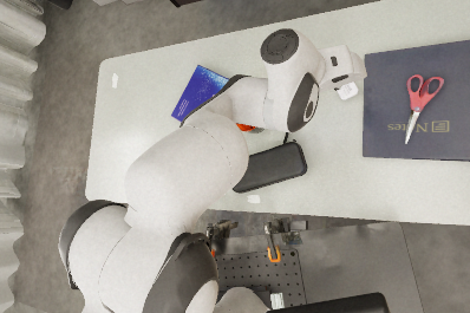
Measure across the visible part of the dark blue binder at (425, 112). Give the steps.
Actual size ≈ 28.9 cm
Edges: (425, 46), (425, 159)
Size in the image = 159 - 46 = 113 px
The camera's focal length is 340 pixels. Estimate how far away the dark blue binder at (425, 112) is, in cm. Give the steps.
Distance = focal length · actual size / size in the image = 340 · 28.9 / 113 = 87.0 cm
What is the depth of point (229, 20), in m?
2.050
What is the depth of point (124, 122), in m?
1.337
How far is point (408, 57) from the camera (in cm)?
88.0
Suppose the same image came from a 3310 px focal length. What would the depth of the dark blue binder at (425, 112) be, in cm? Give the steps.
Distance = focal length · actual size / size in the image = 3310 · 28.9 / 113 = 846.5 cm
